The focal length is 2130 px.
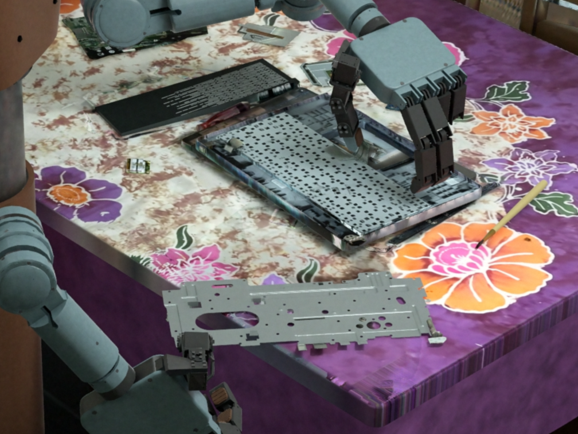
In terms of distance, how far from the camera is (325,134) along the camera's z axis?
272.3cm

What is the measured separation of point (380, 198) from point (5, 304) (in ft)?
2.207

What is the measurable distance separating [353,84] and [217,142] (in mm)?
228

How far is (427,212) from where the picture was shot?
101.01 inches

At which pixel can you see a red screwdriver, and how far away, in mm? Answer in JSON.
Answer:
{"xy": [239, 107], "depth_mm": 2786}

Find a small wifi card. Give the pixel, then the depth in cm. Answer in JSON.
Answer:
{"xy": [137, 167], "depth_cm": 266.7}

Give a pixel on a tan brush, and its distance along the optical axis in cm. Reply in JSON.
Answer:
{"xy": [542, 185], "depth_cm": 265.3}

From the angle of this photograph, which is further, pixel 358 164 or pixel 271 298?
pixel 358 164

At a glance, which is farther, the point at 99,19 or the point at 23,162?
the point at 99,19

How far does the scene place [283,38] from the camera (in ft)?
9.797

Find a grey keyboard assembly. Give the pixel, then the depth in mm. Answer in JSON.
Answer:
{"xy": [327, 180], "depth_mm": 2615}

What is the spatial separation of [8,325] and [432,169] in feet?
1.769

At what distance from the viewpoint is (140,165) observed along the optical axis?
2671 mm

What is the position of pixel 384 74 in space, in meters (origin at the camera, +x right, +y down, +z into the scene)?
(0.113, -0.169, 2.530)

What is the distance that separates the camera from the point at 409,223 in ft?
8.376

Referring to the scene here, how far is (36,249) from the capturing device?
2.049 metres

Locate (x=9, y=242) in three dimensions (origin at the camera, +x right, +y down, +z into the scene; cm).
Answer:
(-26.9, 2.5, 204.8)

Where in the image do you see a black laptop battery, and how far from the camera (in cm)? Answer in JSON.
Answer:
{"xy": [173, 103], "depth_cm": 280.2}

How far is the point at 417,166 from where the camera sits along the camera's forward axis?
253.1 centimetres

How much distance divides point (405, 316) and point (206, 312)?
0.225 m

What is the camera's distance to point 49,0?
2.395 m
